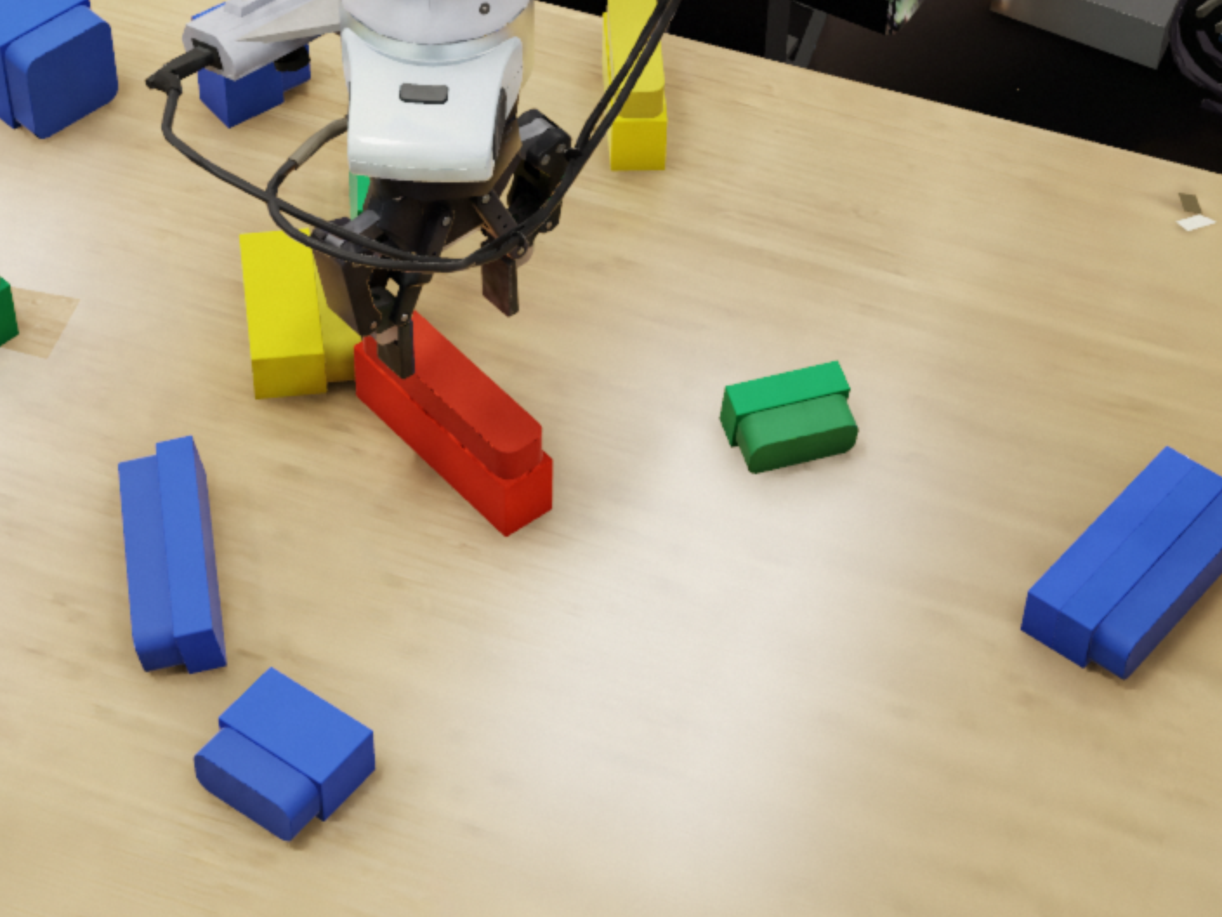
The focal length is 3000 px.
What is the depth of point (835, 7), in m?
1.822
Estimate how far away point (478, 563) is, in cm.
151.5
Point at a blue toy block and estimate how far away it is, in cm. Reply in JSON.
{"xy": [42, 68], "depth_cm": 168.0}
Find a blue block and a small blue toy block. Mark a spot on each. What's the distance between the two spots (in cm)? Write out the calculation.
Blue block: pixel (1118, 626), depth ≈ 146.0 cm
Small blue toy block: pixel (254, 749), depth ≈ 139.6 cm
Gap across the image ≈ 41.6 cm
Depth gap = 146.0 - 139.6 = 6.4 cm
Total distance = √(gap across the image² + depth gap²) = √(41.6² + 6.4²) = 42.1 cm
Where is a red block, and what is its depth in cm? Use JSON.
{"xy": [483, 428], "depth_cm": 149.8}
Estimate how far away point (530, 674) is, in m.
1.468
